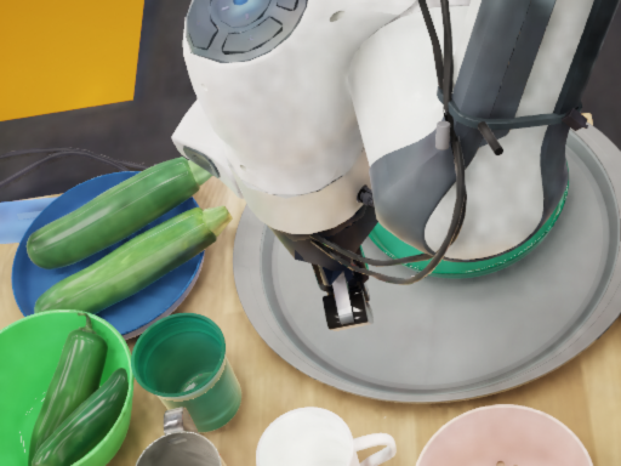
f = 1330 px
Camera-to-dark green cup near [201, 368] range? approx. 1.117 m
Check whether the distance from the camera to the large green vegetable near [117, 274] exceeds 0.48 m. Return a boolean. true
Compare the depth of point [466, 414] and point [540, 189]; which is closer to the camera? point [540, 189]
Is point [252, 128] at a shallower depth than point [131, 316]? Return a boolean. true
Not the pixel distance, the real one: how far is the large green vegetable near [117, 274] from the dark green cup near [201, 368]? approx. 0.114 m
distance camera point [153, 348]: approx. 1.071 m
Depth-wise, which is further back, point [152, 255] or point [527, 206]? point [152, 255]
